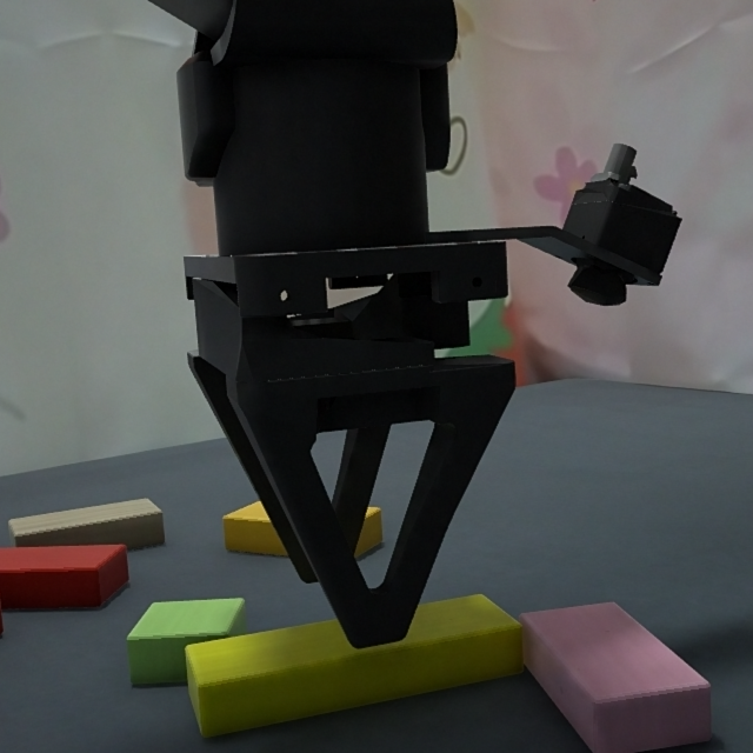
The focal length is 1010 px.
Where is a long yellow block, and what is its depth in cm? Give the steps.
Location: (221, 699)
Edges: (189, 692), (522, 626)
Size in pixels = sqrt((522 - 189)^2 + (692 - 626)^2) = 339 px
Physical size ≈ 9.4 cm
Depth = focal length * physical size / size in pixels = 1010 * 9.4 / 339 = 28.0 cm
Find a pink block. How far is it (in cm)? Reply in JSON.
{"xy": [648, 684], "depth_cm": 24.5}
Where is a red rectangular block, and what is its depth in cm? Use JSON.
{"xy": [35, 571], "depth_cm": 36.7}
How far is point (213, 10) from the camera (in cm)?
25.9
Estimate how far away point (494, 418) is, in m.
0.246
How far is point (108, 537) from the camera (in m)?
0.435
